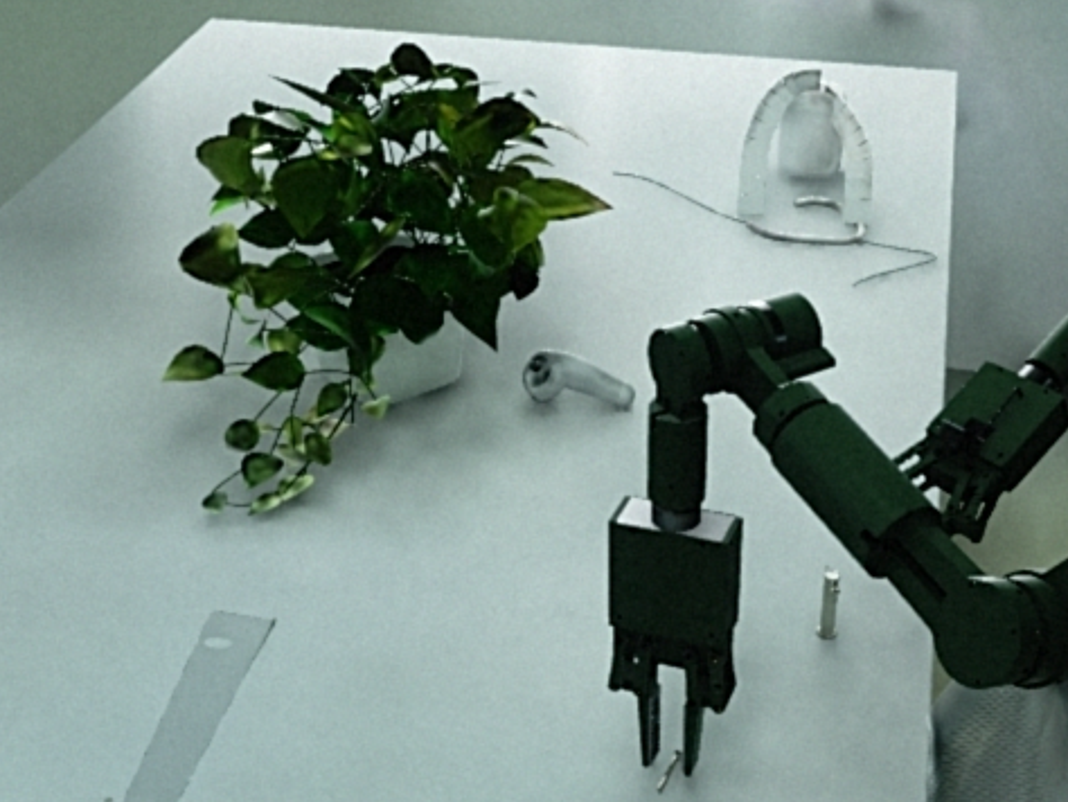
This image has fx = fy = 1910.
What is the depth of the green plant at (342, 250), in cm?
195.5
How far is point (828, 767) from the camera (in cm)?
153.8
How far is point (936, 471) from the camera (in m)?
1.72
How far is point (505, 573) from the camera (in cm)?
175.2
